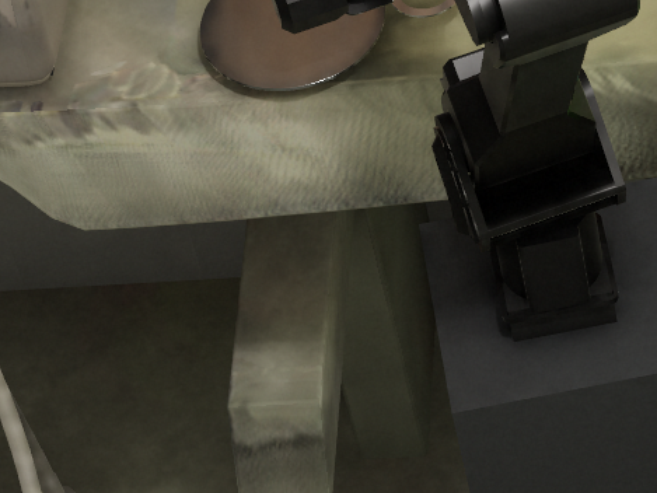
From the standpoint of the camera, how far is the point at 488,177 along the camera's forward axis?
5.819 ft

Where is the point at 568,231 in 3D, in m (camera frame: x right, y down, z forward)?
(0.129, -0.008, 1.796)

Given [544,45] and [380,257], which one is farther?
[380,257]

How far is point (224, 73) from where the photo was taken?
2.002 m

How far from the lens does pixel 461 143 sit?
5.825 feet

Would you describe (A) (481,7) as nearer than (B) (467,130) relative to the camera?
Yes

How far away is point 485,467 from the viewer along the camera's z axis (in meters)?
1.872

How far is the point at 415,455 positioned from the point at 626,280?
1061 mm

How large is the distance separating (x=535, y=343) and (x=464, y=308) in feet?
0.163

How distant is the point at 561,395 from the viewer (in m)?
1.832

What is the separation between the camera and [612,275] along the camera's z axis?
184.5 centimetres

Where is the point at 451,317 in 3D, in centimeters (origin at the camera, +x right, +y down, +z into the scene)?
(6.9, 4.0, 187.7)

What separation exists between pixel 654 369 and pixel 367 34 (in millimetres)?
303

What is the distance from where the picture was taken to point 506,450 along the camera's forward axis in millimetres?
1863

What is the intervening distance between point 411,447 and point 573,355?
1.071 meters

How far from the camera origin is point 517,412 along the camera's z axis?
183.9 cm

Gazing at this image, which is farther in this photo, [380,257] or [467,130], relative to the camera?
[380,257]

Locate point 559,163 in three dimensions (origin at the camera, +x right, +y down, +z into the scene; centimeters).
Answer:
(12.6, -4.5, 182.0)

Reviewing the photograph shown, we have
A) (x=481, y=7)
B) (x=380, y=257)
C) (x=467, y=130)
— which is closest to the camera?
(x=481, y=7)

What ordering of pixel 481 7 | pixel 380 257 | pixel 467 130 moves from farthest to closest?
pixel 380 257 > pixel 467 130 > pixel 481 7

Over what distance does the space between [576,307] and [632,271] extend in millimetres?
57

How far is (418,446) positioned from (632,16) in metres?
1.403

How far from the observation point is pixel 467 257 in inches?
74.92
